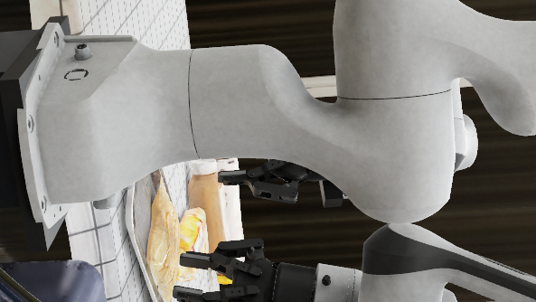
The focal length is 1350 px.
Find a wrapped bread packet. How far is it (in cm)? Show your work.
Pixel: (157, 247)
Endpoints: (160, 294), (167, 193)
Span in pixels = sqrt((167 - 160)^2 + (294 - 193)^2) = 101 px
Real span: about 13.8 cm
Depth = focal length * real span / span in pixels = 1350 * 13.8 / 101 = 184.5 cm
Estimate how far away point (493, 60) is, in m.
1.261
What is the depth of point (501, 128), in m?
2.797
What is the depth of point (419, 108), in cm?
125.9
